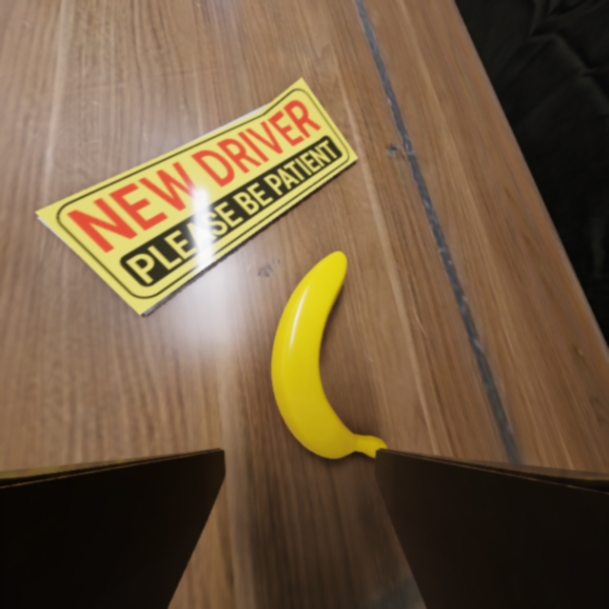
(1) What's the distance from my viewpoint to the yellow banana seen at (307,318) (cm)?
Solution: 12.9
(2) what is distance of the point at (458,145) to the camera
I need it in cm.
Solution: 28.4
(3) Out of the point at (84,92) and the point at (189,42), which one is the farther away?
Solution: point at (189,42)
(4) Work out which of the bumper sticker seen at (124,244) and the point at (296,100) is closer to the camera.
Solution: bumper sticker seen at (124,244)
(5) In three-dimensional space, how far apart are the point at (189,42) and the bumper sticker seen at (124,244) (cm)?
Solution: 24.1
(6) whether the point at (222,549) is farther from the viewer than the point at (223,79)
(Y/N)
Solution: N
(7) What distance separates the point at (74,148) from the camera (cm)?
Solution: 14.7
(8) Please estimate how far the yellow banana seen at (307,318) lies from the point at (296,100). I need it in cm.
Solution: 24.2
